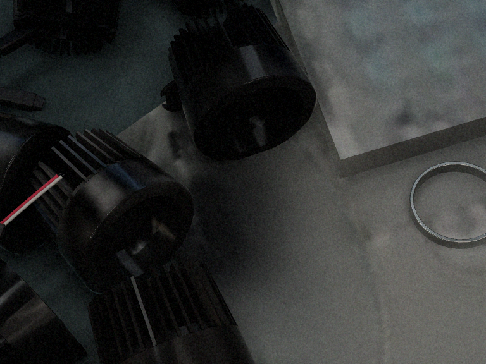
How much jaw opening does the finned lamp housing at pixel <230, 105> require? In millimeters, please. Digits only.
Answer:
56
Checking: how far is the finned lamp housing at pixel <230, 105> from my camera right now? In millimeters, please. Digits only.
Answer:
508
